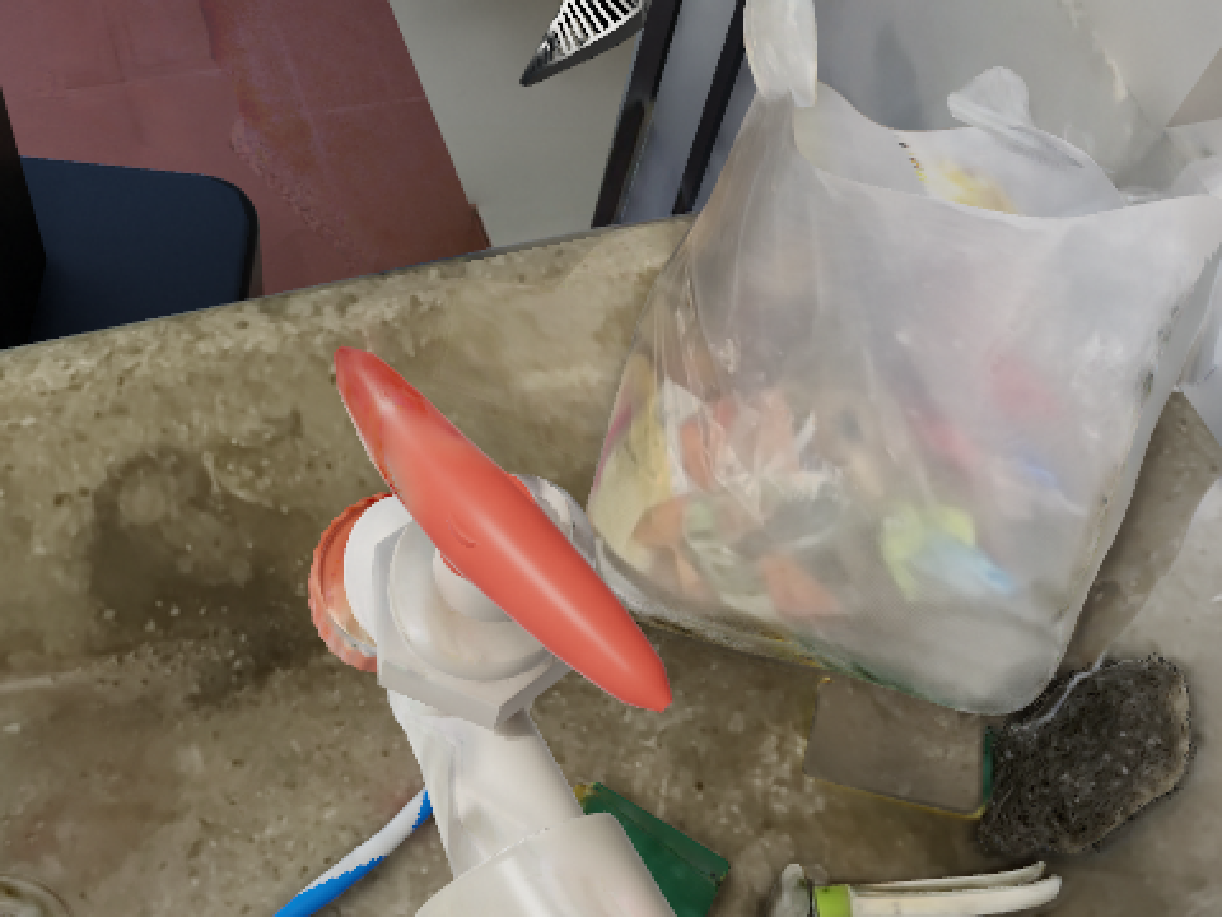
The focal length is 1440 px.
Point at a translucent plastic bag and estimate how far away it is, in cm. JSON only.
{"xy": [915, 383], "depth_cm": 66.6}
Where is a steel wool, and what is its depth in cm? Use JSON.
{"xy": [1045, 773], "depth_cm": 77.9}
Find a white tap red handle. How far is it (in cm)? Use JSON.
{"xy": [474, 543], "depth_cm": 18.2}
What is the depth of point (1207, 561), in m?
0.787
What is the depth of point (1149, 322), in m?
0.687
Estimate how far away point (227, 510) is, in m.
0.786
